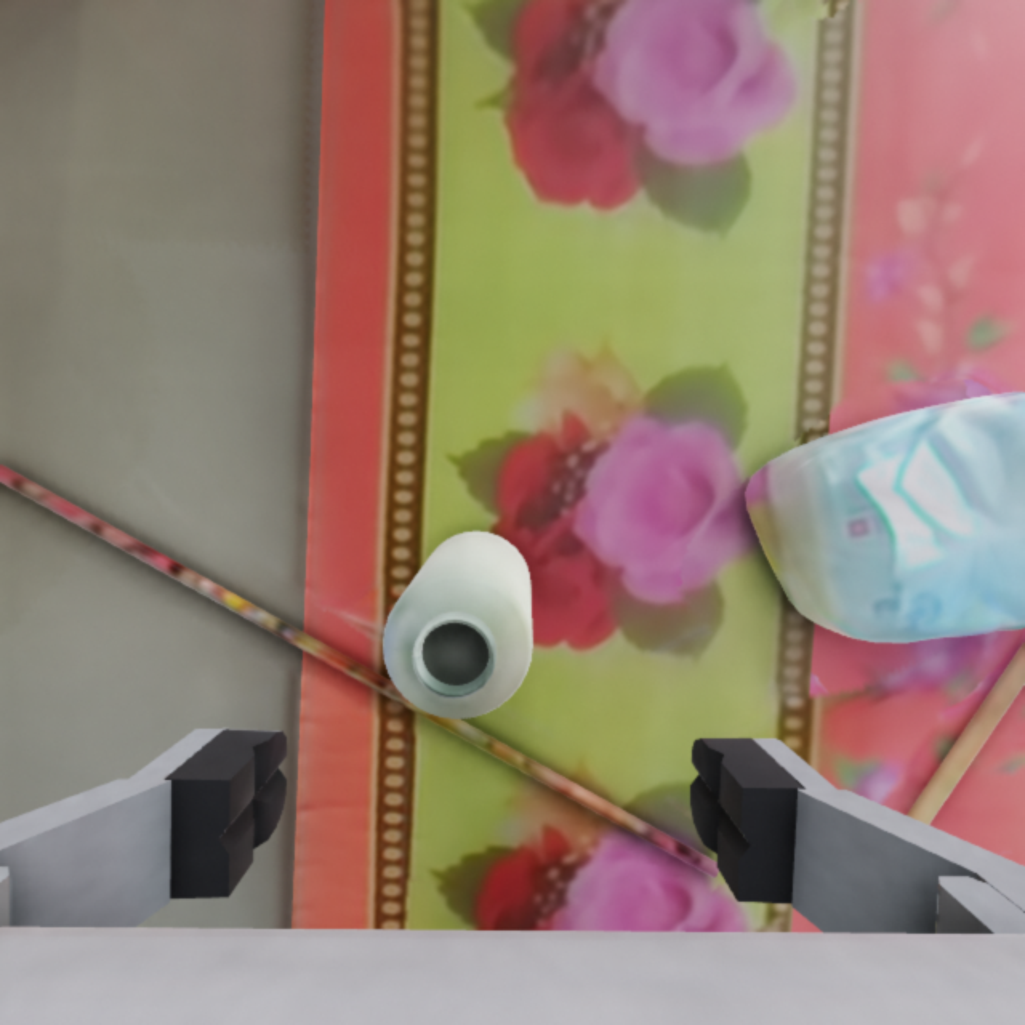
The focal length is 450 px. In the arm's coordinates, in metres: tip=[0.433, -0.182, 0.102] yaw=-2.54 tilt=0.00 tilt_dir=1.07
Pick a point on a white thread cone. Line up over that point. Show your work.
White thread cone: pixel (470, 590)
Where the gripper would land: (495, 664)
Offset right in the picture ≈ -0.009 m
Offset up in the picture ≈ 0.023 m
Picture right, in the arm's axes = (cos(yaw), sin(yaw)) = (cos(-2.54), sin(-2.54)) = (-0.824, -0.566)
Picture up, in the arm's axes = (-sin(yaw), cos(yaw)) = (0.566, -0.824)
Move = offset right · picture right + offset up · picture up = -0.009 · (-0.824, -0.566) + 0.023 · (0.566, -0.824) = (0.020, -0.014) m
Goal = tip + move = (0.433, -0.182) + (0.020, -0.014) = (0.453, -0.196) m
Distance to move = √(0.020² + (-0.014)²) = 0.024 m
Lined up to begin with (within 0.02 m)? 0.024 ≥ 0.02, so no
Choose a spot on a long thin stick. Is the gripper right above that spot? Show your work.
Long thin stick: pixel (1000, 695)
Where the gripper would land: (495, 664)
Offset right in the picture ≈ 0.276 m
Offset up in the picture ≈ -0.049 m
Picture right, in the arm's axes = (cos(yaw), sin(yaw)) = (cos(-2.54), sin(-2.54)) = (-0.824, -0.566)
Picture up, in the arm's axes = (-sin(yaw), cos(yaw)) = (0.566, -0.824)
Move = offset right · picture right + offset up · picture up = 0.276 · (-0.824, -0.566) + (-0.049) · (0.566, -0.824) = (-0.255, -0.116) m
Goal = tip + move = (0.433, -0.182) + (-0.255, -0.116) = (0.178, -0.298) m
Distance to move = √((-0.255)² + (-0.116)²) = 0.280 m
Lined up (within 0.02 m)? 0.280 ≥ 0.02, so no
